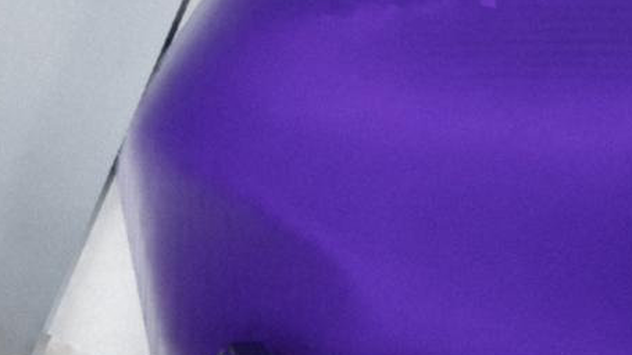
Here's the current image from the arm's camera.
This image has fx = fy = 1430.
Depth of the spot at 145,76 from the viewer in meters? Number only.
0.175
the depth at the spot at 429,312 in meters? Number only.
0.172
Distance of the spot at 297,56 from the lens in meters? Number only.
0.169
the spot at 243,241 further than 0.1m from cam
Yes.
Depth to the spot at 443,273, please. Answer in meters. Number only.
0.171
